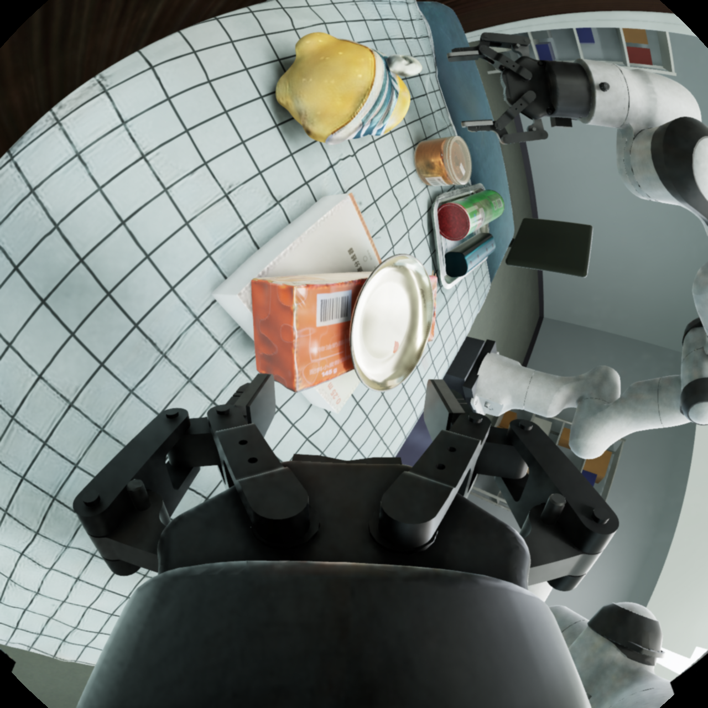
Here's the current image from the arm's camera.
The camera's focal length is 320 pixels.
Is it the case that the yellow plush toy at (342, 104) lies farther from the camera than the green can at (478, 208)?
(A) Yes
(B) No
B
quick check: the point at (421, 694) or the clear plastic jar at (426, 154) closer to cam?
(A) the clear plastic jar at (426, 154)
(B) the point at (421, 694)
B
Along the optical axis, what's the offset from the point at (27, 274) to the point at (78, 479)?
(A) 8.9 cm
(B) 5.6 cm
B
Give the depth of the white box at (308, 244) relative to the camera.
(A) 14.5 cm
(B) 29.4 cm
B
Estimate depth: the round metal plate at (375, 316).
(A) 10.7 cm
(B) 30.5 cm
(C) 21.5 cm
(D) 15.2 cm
B
Could you estimate how far the point at (169, 386) is from the camera?
(A) 26.8 cm
(B) 44.3 cm
(C) 121.4 cm
(D) 73.3 cm
A
